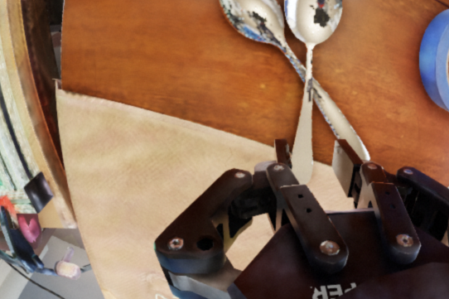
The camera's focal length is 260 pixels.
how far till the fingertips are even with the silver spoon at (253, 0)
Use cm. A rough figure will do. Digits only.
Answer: 5
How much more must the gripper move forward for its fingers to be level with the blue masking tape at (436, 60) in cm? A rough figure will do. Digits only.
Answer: 4
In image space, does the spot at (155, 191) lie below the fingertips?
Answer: yes
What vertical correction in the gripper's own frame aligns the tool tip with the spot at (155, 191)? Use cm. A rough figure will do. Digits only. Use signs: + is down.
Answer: 8
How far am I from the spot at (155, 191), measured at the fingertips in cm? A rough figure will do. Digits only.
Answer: 17
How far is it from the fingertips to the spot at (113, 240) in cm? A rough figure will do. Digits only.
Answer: 28
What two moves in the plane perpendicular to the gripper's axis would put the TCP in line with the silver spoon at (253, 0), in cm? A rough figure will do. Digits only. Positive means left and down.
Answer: [4, -10]
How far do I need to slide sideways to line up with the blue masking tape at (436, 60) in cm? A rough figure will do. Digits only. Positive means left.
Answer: -11
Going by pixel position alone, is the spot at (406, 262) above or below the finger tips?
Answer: below
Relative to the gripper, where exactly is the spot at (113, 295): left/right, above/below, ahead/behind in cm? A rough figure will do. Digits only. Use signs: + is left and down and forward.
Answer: [28, 29, 6]
